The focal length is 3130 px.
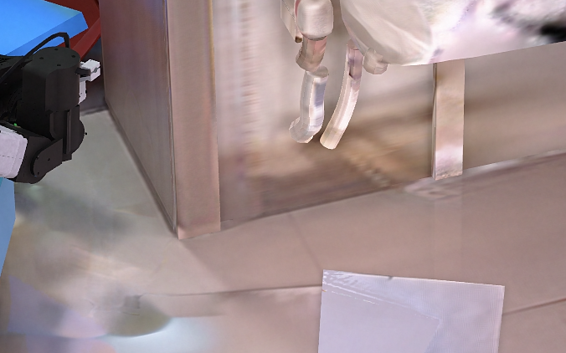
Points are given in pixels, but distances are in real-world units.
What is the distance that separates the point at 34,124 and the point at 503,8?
0.592m

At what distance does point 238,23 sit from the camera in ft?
12.862

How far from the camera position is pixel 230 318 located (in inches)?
155.02

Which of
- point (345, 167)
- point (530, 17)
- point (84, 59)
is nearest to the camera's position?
point (530, 17)

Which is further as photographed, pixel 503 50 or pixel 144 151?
pixel 144 151

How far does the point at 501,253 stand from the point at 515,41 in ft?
1.014

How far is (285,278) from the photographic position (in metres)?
4.000

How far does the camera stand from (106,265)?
4.027 meters

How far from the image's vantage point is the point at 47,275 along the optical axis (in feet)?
13.164

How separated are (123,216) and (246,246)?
0.576ft

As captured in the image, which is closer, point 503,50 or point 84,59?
point 503,50

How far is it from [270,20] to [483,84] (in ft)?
1.100

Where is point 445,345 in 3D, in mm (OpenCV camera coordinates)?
(202, 210, 3884)

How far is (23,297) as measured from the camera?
13.051ft

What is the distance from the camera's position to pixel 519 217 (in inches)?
161.15

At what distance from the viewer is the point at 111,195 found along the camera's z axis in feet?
13.603

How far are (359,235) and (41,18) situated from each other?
0.500 metres

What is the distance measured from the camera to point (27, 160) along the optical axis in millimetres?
3686

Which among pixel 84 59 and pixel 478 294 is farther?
pixel 84 59

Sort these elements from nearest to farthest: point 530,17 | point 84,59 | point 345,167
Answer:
1. point 530,17
2. point 345,167
3. point 84,59

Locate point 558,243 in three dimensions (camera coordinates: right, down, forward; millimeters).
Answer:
(356, 86, 4048)

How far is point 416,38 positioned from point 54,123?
0.455 meters

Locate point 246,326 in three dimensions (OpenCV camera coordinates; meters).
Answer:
(-0.046, 0.188, 3.924)
